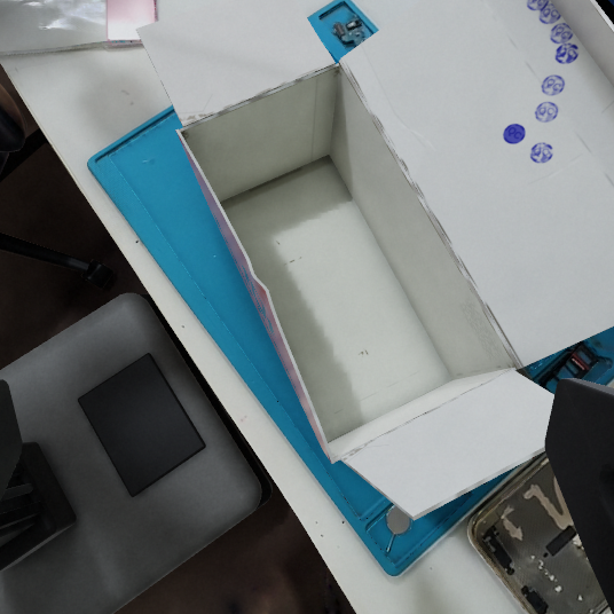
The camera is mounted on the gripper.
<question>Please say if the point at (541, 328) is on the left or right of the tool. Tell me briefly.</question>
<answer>Going by the photo, right.</answer>
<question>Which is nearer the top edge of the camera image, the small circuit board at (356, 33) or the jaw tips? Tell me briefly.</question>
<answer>The small circuit board at (356, 33) is nearer the top of the camera image than the jaw tips.</answer>
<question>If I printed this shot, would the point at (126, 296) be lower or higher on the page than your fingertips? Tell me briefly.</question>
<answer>The point at (126, 296) is higher in the shot.</answer>
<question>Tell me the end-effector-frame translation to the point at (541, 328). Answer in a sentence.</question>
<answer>In the end effector's own frame, reaching the point at (541, 328) takes a move of 0.107 meters right, 0.045 meters down and 0.124 meters forward.</answer>
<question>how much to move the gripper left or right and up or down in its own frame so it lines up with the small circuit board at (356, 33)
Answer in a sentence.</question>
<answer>Aligning the claw with the small circuit board at (356, 33) in the gripper's own frame takes 0.047 meters right and 0.088 meters up.</answer>
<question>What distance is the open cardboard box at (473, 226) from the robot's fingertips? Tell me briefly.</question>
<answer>Something like 0.173 meters.</answer>
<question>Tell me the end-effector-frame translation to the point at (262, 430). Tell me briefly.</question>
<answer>Looks like 0.019 meters left, 0.145 meters down and 0.184 meters forward.</answer>
